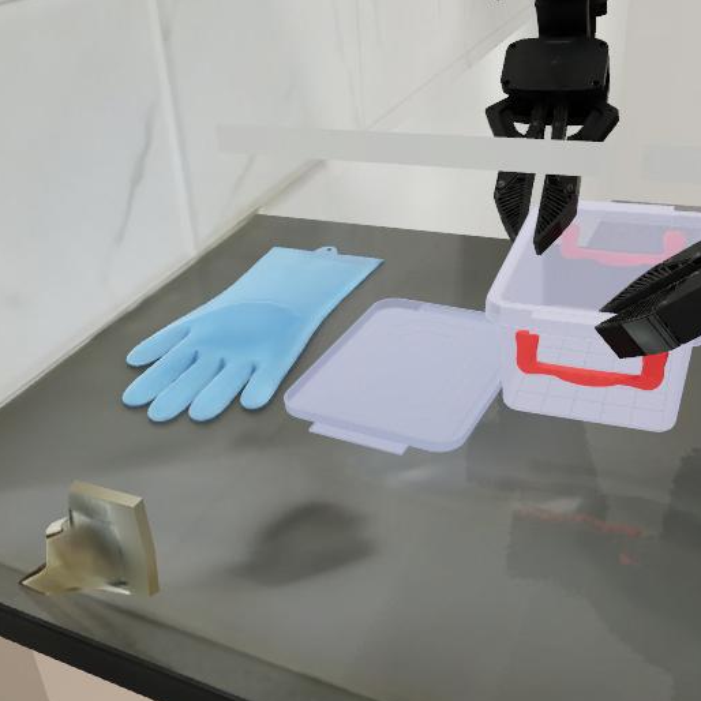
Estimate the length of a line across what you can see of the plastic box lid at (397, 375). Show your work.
Real size ≈ 15.3 cm
Edge pixels: (316, 362), (497, 392)
Size in the image = √((497 - 316)² + (392 - 362)²) = 183 px
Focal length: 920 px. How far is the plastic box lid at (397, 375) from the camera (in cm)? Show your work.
Distance = focal length × real size / size in the image = 920 × 15.3 / 183 = 76.9 cm
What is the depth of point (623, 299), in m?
0.57
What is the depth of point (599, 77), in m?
0.71
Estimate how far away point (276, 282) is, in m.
0.92
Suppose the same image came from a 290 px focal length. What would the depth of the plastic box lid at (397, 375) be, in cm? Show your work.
Distance = focal length × real size / size in the image = 290 × 15.3 / 183 = 24.2 cm
